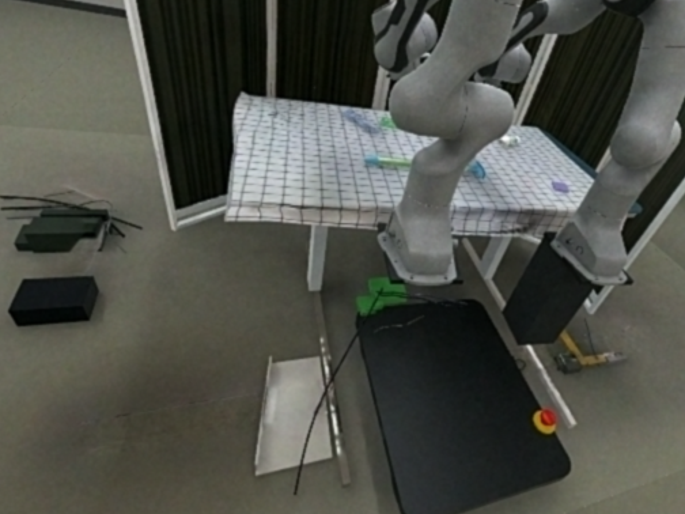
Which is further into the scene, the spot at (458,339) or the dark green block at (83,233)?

dark green block at (83,233)

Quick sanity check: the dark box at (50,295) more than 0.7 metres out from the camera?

yes

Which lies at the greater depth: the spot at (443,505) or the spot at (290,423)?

spot at (290,423)

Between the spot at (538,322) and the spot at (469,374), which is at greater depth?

spot at (469,374)

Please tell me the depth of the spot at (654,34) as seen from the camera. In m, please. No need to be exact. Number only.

0.7

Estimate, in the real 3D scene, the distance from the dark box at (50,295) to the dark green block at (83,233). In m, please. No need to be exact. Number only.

0.3

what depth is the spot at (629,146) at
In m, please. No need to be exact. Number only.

0.7

